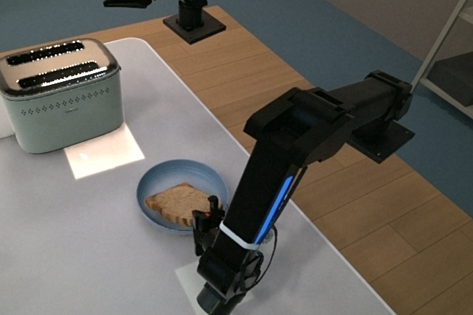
- width (the pale green toaster at <44, 90>): 26.9 cm.
